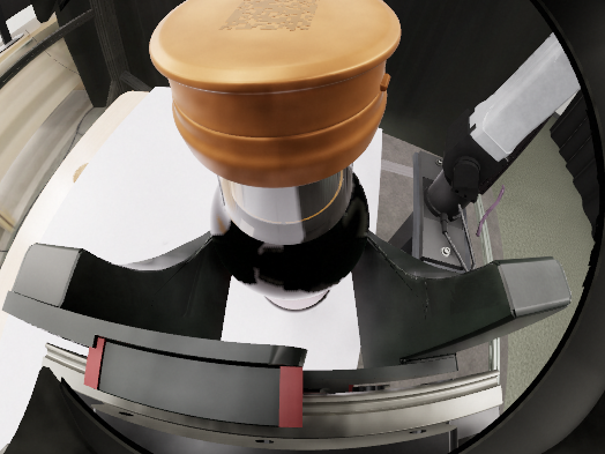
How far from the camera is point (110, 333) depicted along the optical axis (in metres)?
0.030

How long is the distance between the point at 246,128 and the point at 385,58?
0.020 metres

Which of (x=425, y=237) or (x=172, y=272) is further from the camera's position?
(x=425, y=237)

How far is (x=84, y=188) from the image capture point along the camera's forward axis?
348 mm

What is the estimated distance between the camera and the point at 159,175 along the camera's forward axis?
14.88 inches

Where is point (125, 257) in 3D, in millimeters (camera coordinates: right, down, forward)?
(-233, 41, 309)

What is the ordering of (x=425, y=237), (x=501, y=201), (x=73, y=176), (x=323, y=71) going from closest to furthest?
(x=323, y=71) < (x=425, y=237) < (x=73, y=176) < (x=501, y=201)

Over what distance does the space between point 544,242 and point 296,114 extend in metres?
2.020

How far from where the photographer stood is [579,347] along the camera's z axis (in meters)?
0.009

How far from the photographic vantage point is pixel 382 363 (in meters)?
0.091

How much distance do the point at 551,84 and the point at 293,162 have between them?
29.9 cm

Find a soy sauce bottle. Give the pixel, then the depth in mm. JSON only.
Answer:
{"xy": [268, 83], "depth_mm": 26}

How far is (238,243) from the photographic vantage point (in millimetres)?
85

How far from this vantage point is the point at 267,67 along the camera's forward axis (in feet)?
0.086

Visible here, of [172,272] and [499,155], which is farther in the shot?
[499,155]

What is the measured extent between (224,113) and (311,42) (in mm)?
14

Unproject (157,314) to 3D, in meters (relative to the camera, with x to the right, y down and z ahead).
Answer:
(-0.039, 0.024, 0.065)

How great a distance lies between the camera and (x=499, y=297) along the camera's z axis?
0.117 ft
